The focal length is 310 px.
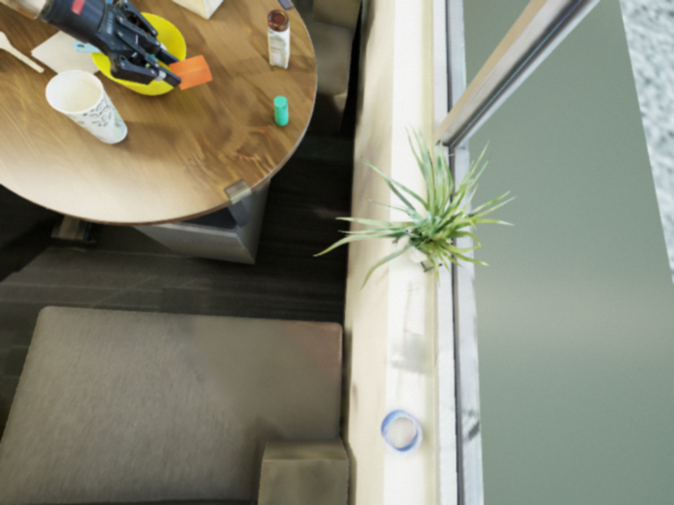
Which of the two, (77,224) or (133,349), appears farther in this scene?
(77,224)

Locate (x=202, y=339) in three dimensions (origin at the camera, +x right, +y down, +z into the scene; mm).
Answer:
(-523, 339, 1184)

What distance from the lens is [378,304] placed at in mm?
953

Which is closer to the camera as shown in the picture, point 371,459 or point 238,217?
point 371,459

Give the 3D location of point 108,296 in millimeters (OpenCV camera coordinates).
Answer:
(-1128, 219, 1506)

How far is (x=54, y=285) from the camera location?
148.7 centimetres

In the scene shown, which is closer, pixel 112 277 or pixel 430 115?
pixel 430 115

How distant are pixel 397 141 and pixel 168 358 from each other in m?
1.14

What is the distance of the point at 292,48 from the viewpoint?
0.75m

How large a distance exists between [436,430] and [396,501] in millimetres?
192

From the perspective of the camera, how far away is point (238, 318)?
1.23 m

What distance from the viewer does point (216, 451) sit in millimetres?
1101

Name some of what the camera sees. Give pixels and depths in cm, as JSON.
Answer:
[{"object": "green cylinder block", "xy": [282, 119], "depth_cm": 67.9}, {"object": "blue ring", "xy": [407, 449], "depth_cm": 75.7}, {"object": "cream spoon", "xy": [6, 46], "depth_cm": 63.6}, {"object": "spice jar", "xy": [276, 50], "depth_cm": 68.5}, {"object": "white patterned paper cup", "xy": [81, 105], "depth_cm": 58.6}, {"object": "green potted plant", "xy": [424, 245], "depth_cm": 75.6}]

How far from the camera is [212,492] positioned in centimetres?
107.2

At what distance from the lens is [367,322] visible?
108.5cm

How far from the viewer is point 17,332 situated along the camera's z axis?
1.42 metres

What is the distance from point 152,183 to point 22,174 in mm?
234

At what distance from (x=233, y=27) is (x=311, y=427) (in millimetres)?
1291
